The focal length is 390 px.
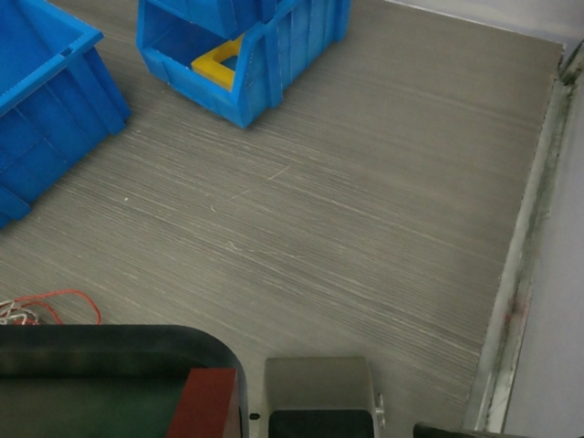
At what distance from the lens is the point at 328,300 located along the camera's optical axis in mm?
358

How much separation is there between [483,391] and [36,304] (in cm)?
41.1

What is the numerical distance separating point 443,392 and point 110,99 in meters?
0.439

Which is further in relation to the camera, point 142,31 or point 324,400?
point 142,31

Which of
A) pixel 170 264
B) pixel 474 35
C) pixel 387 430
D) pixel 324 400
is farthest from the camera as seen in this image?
pixel 474 35

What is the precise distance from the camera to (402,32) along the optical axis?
510 millimetres

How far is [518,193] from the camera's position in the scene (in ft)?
1.300

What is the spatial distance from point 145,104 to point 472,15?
0.463m

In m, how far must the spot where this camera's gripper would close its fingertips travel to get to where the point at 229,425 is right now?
0.120

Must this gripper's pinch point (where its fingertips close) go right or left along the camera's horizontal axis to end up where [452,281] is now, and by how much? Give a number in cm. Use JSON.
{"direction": "right", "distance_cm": 14.6}

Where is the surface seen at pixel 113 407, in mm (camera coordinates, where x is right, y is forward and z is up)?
(-10, 21, -10)

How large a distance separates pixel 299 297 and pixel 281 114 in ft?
0.720

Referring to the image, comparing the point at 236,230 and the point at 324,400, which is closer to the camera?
the point at 324,400

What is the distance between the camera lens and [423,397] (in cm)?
31.8

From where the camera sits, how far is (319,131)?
44.5 cm

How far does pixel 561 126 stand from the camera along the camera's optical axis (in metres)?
0.500

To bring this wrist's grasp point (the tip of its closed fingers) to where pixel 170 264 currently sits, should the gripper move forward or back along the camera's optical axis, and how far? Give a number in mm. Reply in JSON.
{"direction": "forward", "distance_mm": 254}

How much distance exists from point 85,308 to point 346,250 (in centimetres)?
25.2

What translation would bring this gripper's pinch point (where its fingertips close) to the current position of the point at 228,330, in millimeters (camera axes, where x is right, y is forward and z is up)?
(-58, 222, -37)

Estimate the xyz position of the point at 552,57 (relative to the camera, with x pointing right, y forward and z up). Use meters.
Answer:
(0.317, 0.477, 0.196)

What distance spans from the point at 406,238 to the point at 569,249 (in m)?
0.158

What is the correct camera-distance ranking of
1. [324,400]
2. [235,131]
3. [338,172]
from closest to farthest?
[324,400] → [338,172] → [235,131]

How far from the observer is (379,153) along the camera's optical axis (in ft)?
1.401

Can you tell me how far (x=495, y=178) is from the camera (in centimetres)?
40.6

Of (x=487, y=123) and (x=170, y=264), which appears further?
(x=487, y=123)

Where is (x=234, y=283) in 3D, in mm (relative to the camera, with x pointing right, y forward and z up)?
(-54, 370, -61)

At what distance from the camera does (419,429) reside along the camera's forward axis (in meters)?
0.123
